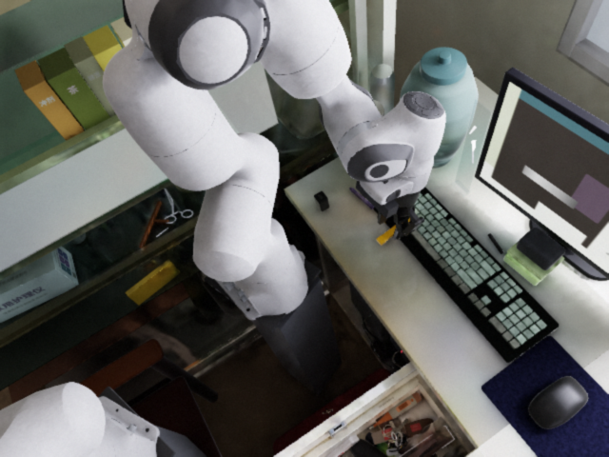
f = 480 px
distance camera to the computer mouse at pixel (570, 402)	839 millimetres.
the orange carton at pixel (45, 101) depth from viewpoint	831 millimetres.
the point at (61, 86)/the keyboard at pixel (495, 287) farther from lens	The keyboard at pixel (495, 287).
